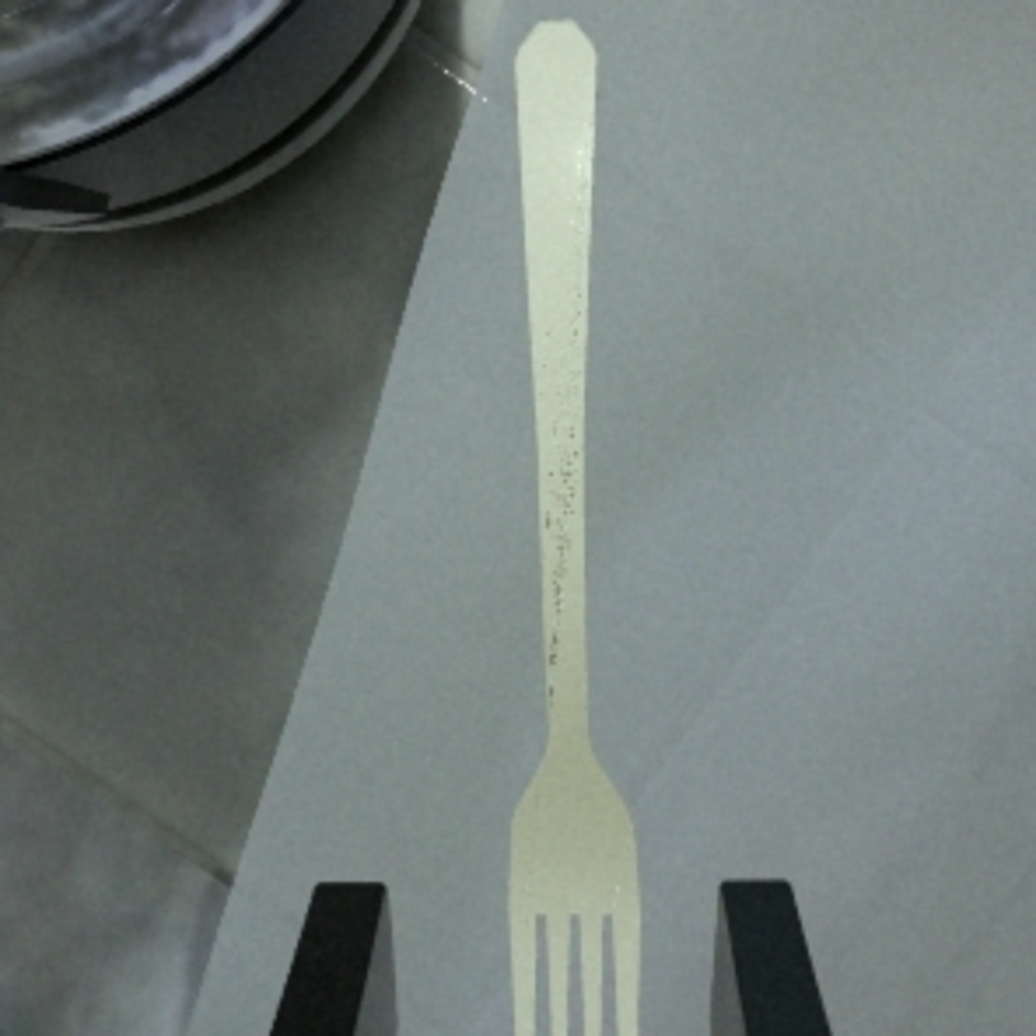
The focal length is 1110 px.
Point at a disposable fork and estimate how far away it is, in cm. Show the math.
Position in the image: (579, 876)
Endpoints: (574, 25), (574, 913)
Size in the image = 913 - 25 = 888 px
Actual size: about 16.5 cm
Depth = focal length * actual size / size in the image = 1110 * 16.5 / 888 = 20.6 cm
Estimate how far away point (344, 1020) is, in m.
0.094
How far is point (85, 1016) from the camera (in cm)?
21.6
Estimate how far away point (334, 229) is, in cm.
21.0
